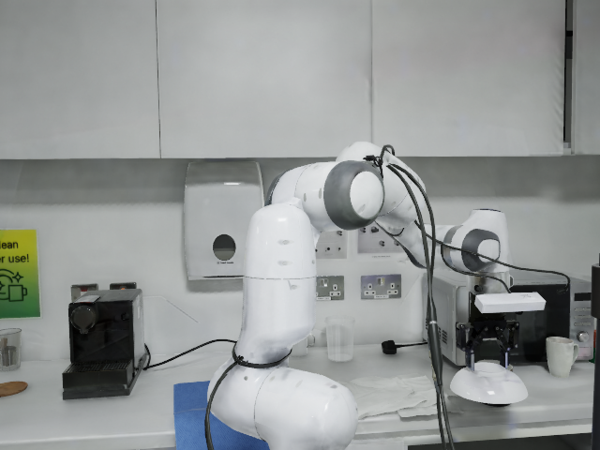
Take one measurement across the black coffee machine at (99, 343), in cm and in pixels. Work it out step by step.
Physical size ≈ 23.2 cm
Edge pixels: (69, 345), (144, 342)
Apparent size = sqrt((144 - 69)^2 + (345 - 342)^2) = 75 px
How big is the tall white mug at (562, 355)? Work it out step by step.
Physical size ≈ 11.6 cm
Edge pixels: (562, 337), (562, 377)
Apparent size = 377 - 337 = 40 px
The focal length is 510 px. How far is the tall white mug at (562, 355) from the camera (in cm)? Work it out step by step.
Depth = focal length * physical size / apparent size = 510 * 11.6 / 40 = 147.9 cm
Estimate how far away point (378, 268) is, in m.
1.787
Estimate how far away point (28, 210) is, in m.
1.646
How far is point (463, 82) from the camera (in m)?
1.488
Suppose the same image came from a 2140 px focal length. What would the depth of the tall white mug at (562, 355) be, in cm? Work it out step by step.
Depth = focal length * physical size / apparent size = 2140 * 11.6 / 40 = 620.6 cm
